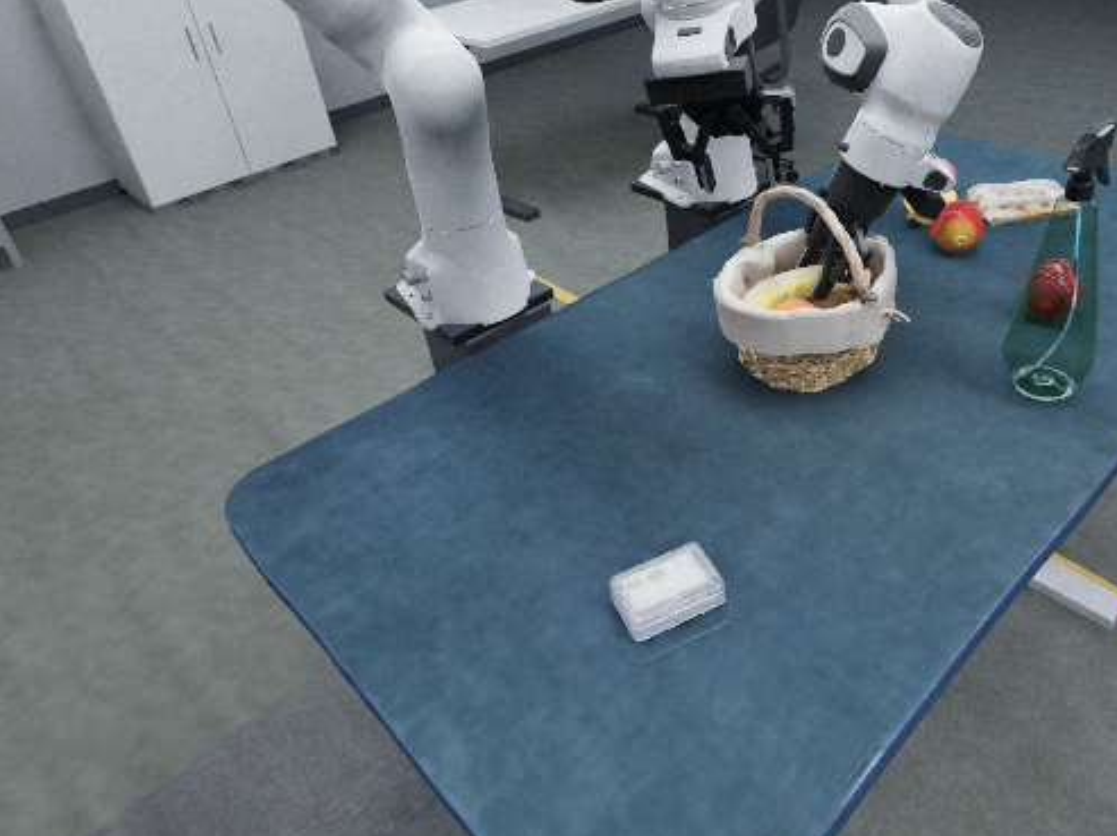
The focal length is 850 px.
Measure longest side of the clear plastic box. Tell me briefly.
Estimated 0.092 m.
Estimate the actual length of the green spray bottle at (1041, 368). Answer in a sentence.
It's 0.222 m long.
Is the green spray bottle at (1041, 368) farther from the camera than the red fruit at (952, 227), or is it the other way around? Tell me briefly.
Looks like the red fruit.
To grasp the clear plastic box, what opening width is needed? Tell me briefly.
Roughly 0.060 m.
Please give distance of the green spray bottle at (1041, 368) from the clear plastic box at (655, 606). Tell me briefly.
Approximately 0.492 m.
